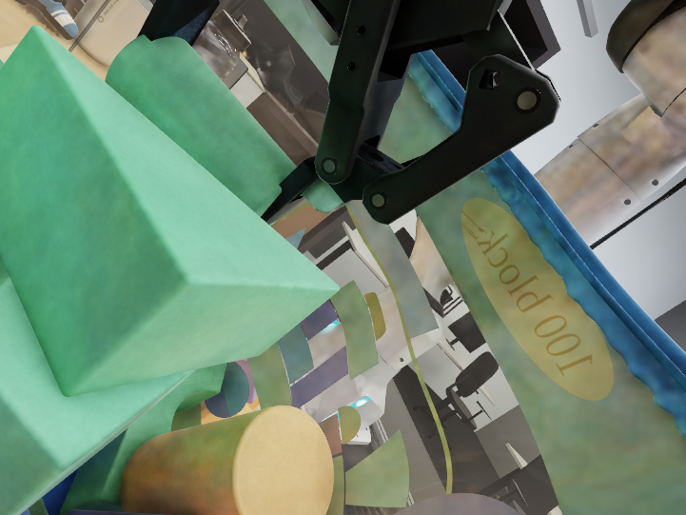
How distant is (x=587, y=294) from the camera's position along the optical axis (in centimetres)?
15.2

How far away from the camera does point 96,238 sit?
0.085m

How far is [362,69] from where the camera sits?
119 millimetres

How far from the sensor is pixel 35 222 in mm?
91

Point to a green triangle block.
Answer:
(83, 257)

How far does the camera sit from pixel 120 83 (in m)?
0.153

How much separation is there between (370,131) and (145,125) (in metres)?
0.066

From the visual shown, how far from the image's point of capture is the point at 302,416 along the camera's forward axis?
0.141 metres

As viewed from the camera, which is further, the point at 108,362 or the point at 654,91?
the point at 654,91

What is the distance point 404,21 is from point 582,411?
11.6 cm

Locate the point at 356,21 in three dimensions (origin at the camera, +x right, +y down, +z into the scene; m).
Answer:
(0.003, -0.061, 0.116)

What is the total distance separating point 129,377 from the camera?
0.097 meters

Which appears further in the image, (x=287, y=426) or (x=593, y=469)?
(x=287, y=426)

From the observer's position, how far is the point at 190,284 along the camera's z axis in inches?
3.04

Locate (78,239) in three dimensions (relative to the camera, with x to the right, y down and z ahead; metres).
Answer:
(-0.053, -0.004, 0.086)

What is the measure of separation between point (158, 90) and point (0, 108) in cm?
6.0

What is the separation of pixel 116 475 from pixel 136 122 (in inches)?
5.25

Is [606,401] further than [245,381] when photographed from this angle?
No
